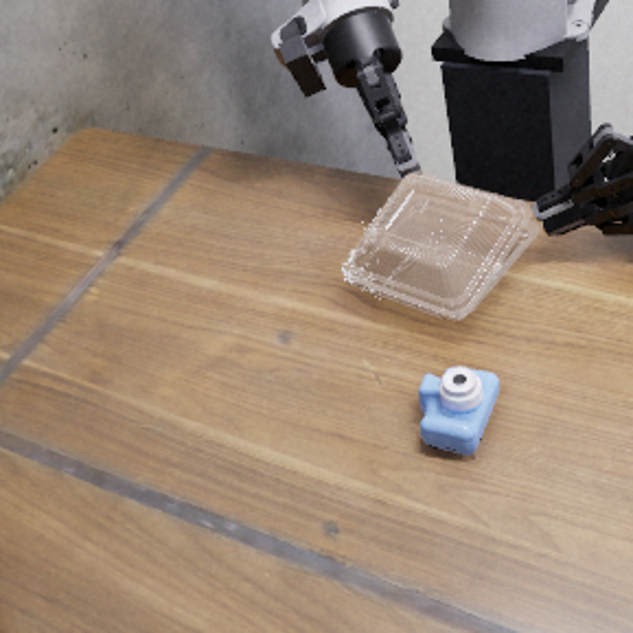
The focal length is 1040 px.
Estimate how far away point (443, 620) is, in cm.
77.7
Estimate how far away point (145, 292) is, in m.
1.15
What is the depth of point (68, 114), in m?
1.43
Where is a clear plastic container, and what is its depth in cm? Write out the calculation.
Location: (450, 250)
Edges: (397, 302), (482, 190)
Size in pixels = sqrt((482 - 397)^2 + (302 - 190)^2) = 141 px
Real size: about 13.1 cm
Distance from the camera = focal length * real size / size in pixels = 1040 * 13.1 / 141 = 96.6 cm
